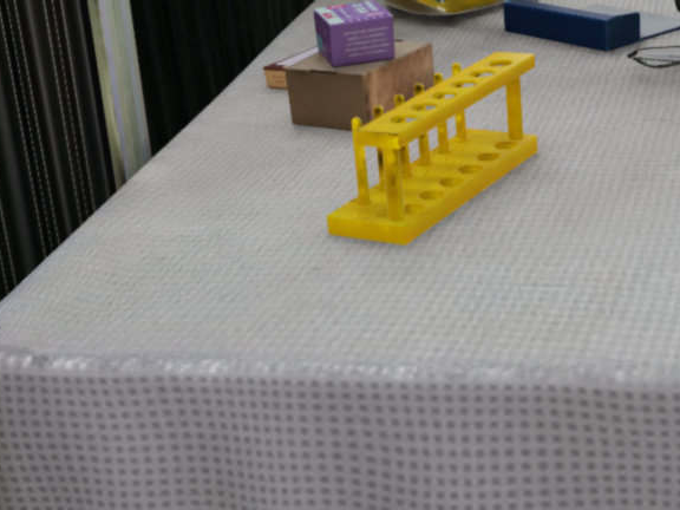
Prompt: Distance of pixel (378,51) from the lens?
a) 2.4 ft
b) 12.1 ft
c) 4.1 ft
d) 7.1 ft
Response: c

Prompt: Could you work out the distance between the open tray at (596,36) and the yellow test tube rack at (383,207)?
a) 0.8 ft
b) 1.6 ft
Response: b

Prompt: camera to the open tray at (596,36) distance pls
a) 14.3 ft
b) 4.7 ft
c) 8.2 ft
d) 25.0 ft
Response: b

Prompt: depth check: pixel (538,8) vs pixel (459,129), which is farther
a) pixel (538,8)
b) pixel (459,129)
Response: a

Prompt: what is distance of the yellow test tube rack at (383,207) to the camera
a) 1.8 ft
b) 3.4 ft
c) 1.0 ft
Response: b

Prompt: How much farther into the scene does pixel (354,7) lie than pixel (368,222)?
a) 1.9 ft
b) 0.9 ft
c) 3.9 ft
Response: b

